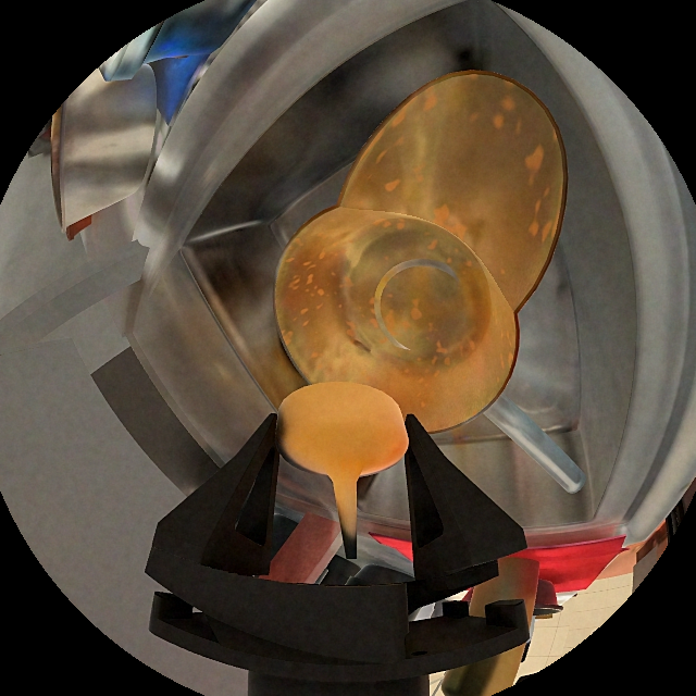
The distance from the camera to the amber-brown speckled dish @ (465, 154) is 0.112 meters.
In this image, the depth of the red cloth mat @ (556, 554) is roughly 0.146 meters.
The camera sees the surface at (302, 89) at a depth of 0.081 meters.
